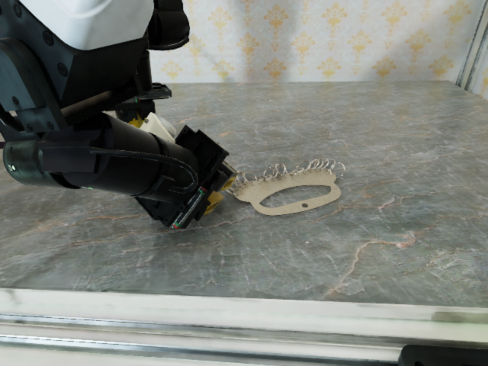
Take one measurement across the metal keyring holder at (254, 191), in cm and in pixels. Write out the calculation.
Real span ~ 14.1 cm
Opposite edges: (234, 195), (333, 182)
Span in the image = sqrt((333 - 234)**2 + (195 - 182)**2) = 100 px
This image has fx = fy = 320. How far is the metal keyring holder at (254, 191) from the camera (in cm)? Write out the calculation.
Distance from the camera = focal length * real span / span in the image = 320 * 14.1 / 100 = 45.1 cm
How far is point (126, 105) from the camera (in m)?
0.457
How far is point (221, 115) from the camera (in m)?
0.672
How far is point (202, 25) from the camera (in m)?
0.816
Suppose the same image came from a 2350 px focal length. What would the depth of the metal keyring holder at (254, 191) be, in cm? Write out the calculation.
Distance from the camera = focal length * real span / span in the image = 2350 * 14.1 / 100 = 331.4 cm
